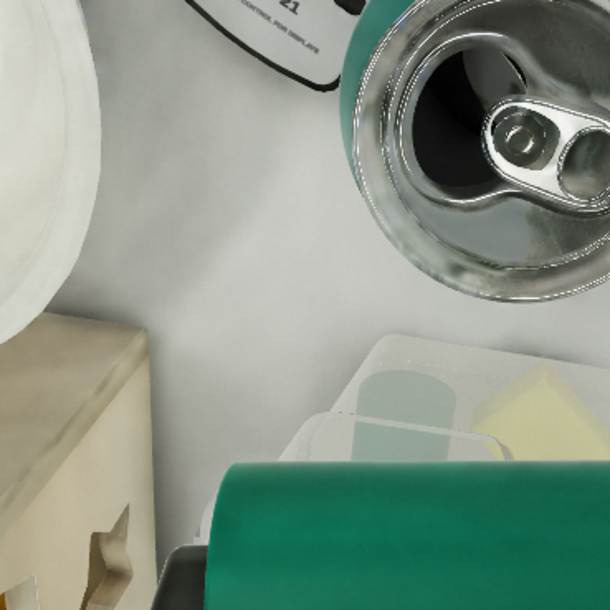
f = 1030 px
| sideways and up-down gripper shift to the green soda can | Right 1 cm; up 3 cm |
